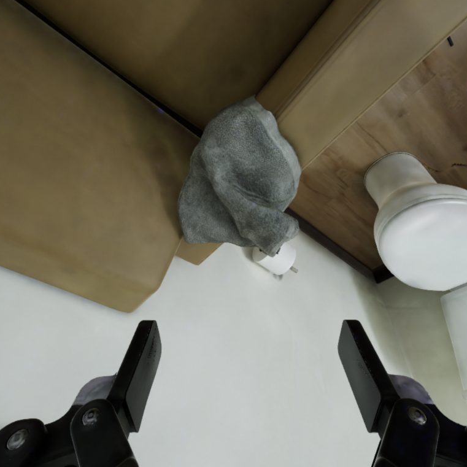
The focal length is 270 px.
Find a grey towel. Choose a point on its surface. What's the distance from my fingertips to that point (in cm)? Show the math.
Where the fingertips would meet: pixel (248, 315), depth: about 14.0 cm
Grey towel: pixel (242, 207), depth: about 43.4 cm
Forward = object depth - fingertip depth = 43.4 - 14.0 = 29.4 cm
Right of the fingertips: about 0.0 cm
Down from the fingertips: about -8.2 cm
Distance = sqrt(forward^2 + right^2 + down^2) = sqrt(29.4^2 + 0.0^2 + (-8.2)^2) = 30.5 cm
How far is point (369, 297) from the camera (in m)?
1.459
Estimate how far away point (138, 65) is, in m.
0.619
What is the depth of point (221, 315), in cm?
73.0
